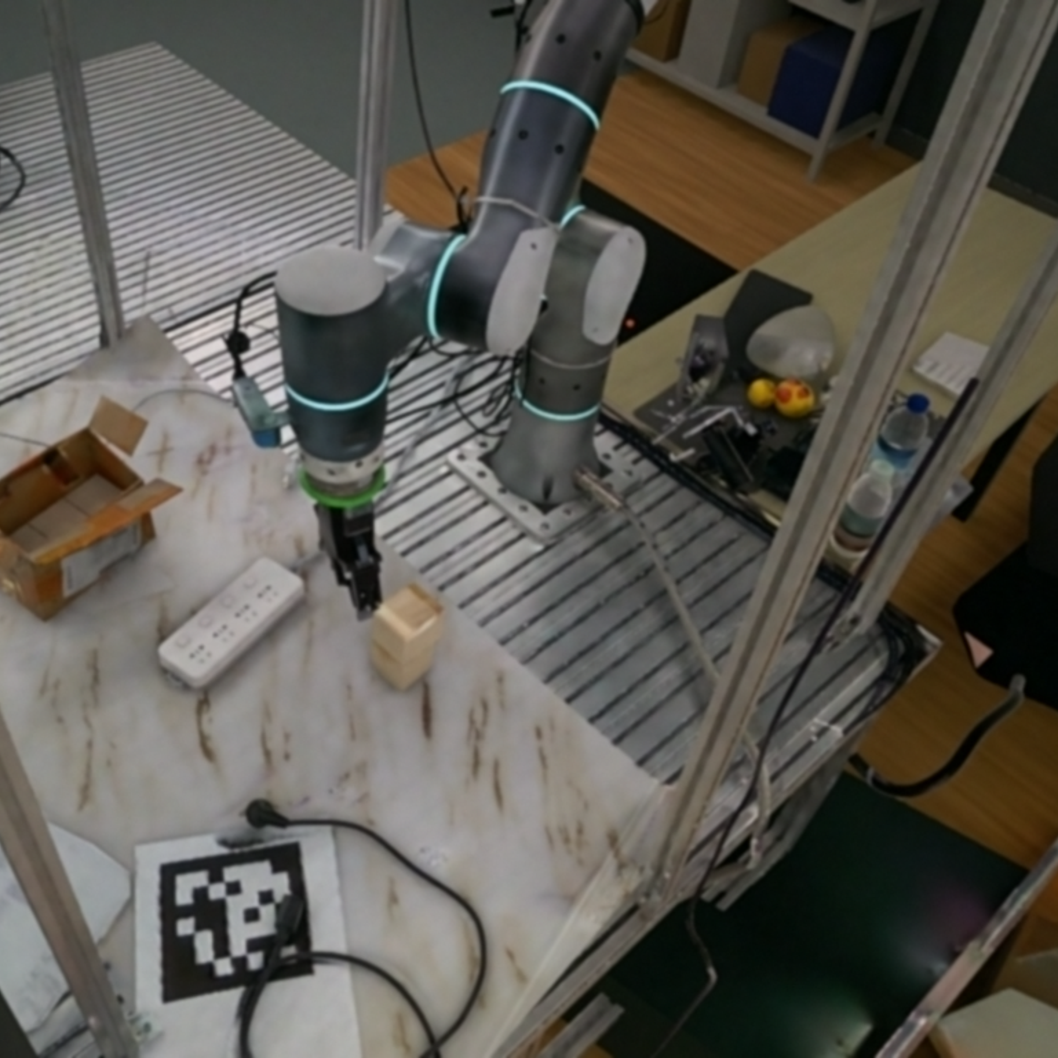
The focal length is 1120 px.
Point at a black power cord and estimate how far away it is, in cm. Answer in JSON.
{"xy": [285, 916], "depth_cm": 120.5}
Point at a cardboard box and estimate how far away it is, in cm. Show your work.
Position in the image: (72, 558)
Edges: (33, 456), (119, 564)
Apparent size = √((119 - 33)² + (564 - 456)²) = 138 px
Real size ≈ 18.2 cm
Distance from the camera = focal length · real size / apparent size = 1120 · 18.2 / 138 = 147.7 cm
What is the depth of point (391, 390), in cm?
183.6
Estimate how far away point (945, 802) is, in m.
2.236
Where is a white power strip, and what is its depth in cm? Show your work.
Position in the image: (194, 646)
Edges: (168, 680), (301, 560)
Apparent size = √((301 - 168)² + (680 - 560)²) = 179 px
Real size ≈ 24.4 cm
Distance from the camera = focal length · real size / apparent size = 1120 · 24.4 / 179 = 152.7 cm
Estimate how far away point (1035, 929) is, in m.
1.995
